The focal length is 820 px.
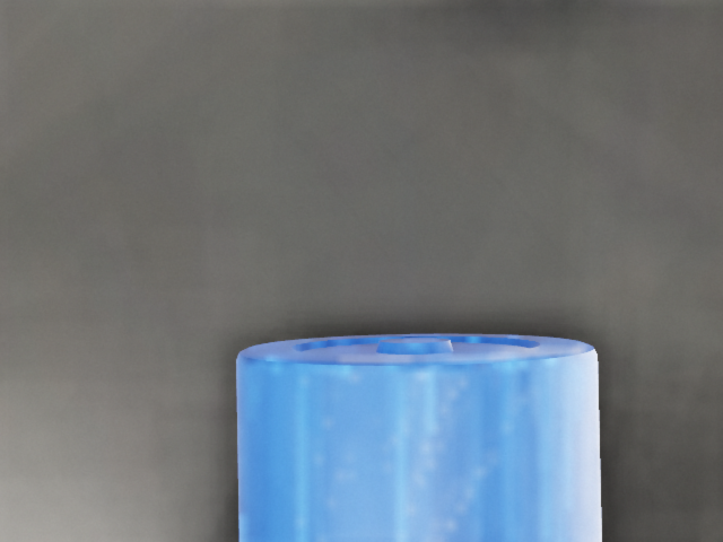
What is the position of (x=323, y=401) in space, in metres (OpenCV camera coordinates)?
(-0.003, 0.010, 0.062)

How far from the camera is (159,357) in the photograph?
0.09 metres

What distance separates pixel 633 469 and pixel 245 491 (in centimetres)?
4.7

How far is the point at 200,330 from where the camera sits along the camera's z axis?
94 millimetres

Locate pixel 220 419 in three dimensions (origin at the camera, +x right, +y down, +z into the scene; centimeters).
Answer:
(-1.6, 1.7, 9.4)

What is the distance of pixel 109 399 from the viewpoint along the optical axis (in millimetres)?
94

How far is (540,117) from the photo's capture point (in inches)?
3.70

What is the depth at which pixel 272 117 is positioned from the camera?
9.5cm

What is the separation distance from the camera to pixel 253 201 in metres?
0.10

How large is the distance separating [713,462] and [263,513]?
2.16 inches

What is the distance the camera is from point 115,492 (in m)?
0.09

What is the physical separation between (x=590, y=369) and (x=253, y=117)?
0.05 m

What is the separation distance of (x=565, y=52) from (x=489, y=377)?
0.161ft

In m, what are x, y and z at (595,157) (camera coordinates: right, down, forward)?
(0.027, -0.013, 0.094)

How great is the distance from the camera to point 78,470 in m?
0.09

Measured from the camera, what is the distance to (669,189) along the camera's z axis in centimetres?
9.4

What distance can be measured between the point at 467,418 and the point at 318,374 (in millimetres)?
12

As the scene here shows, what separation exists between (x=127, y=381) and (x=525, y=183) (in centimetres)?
5.1
